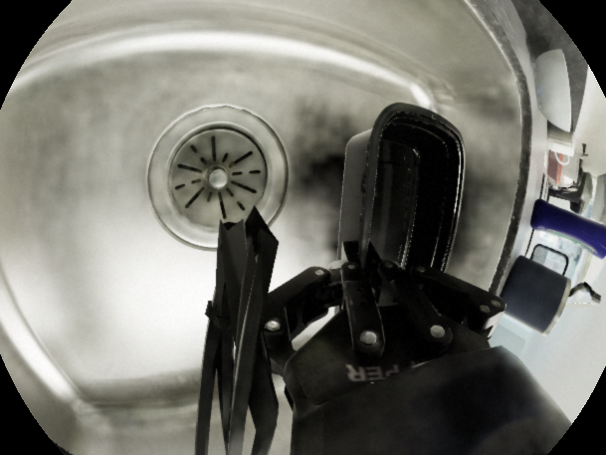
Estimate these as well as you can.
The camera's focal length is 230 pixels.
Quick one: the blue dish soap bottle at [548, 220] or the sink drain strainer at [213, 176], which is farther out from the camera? The blue dish soap bottle.
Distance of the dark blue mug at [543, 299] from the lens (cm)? Approximately 15.8 cm.
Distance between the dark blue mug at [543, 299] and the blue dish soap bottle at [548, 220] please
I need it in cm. Approximately 15.3 cm.
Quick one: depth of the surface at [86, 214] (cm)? Approximately 11.6 cm.
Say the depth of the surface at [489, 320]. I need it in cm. Approximately 7.0 cm.
